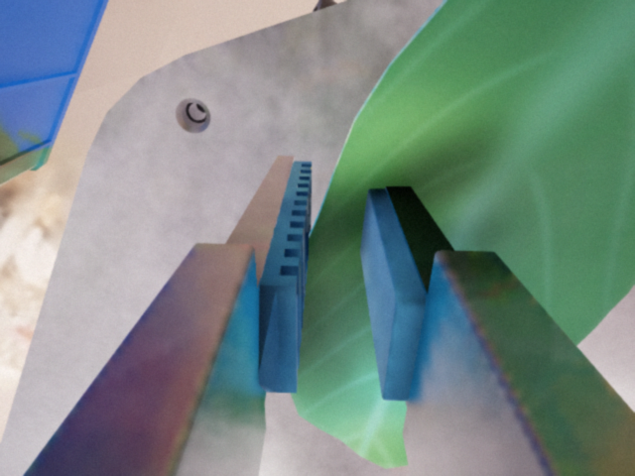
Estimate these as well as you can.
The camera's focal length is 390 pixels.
Less than 20 cm from the camera: is that where point (221,81) is?
A: Yes
B: No
A
Which object lies further away from the lens, point (258,220) or point (229,50)?
A: point (229,50)
B: point (258,220)
A
What distance separates point (375,455) from the camera?
A: 39 cm
B: 74 cm
C: 11 cm
D: 21 cm
C
